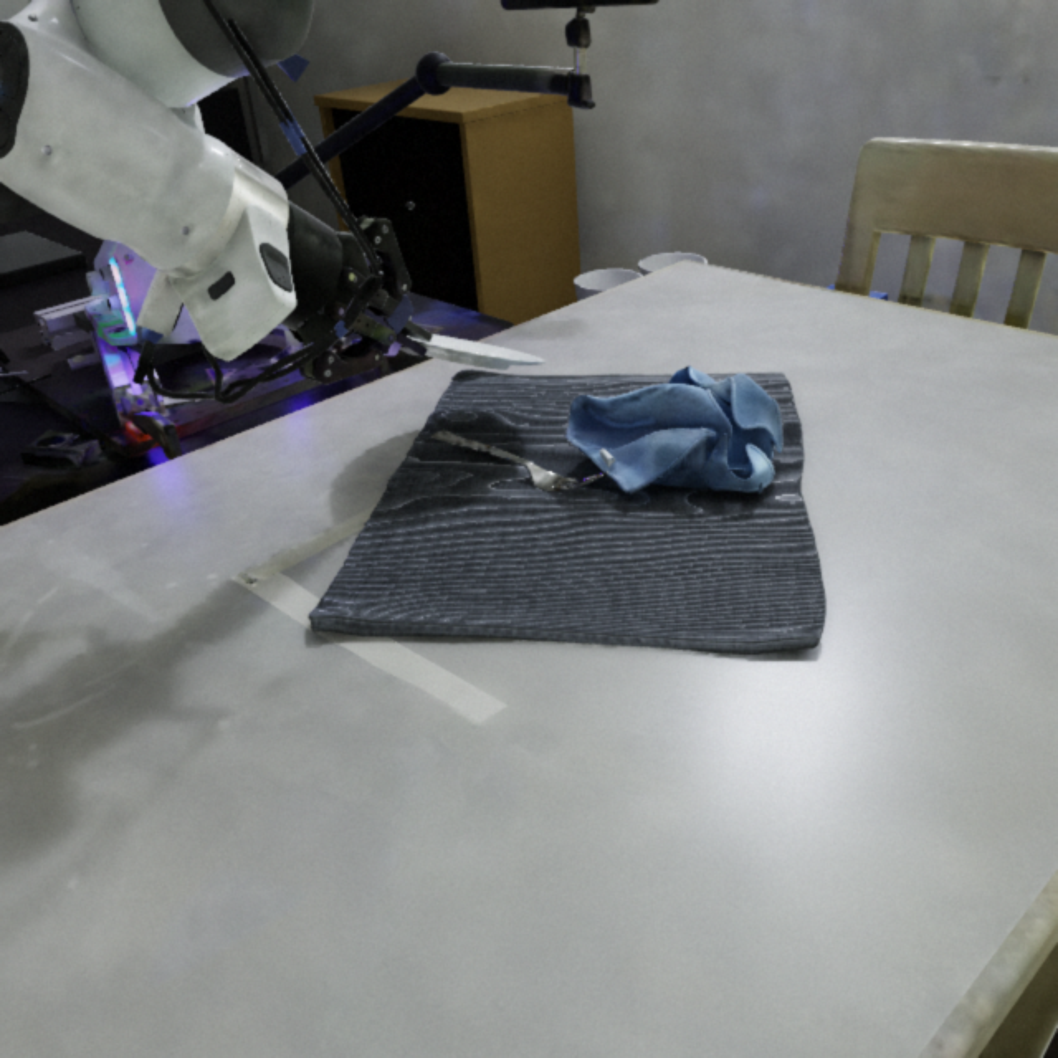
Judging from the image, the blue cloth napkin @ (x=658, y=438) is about 16.8 cm long.
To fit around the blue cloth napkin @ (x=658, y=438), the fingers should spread 9.0 cm.
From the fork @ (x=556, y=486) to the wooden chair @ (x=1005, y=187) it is 66.9 cm.
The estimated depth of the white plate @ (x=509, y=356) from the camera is 89.3 cm.
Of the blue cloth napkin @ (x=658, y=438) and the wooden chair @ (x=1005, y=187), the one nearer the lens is the blue cloth napkin.
